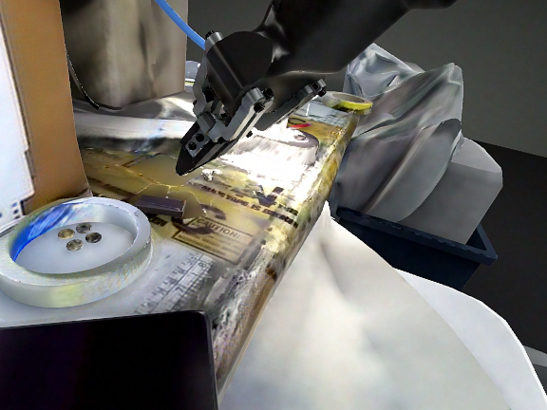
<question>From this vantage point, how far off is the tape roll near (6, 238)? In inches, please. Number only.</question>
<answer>6.9</answer>
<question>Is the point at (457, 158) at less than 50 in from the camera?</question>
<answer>yes</answer>
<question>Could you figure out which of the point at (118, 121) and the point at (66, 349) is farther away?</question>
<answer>point at (118, 121)</answer>
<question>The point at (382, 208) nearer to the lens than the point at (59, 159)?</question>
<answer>no</answer>
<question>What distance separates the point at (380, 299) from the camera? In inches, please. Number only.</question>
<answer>12.9</answer>
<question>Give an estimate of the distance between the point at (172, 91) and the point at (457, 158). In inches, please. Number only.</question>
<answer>28.8</answer>
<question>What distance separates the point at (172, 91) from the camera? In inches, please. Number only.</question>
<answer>18.3</answer>
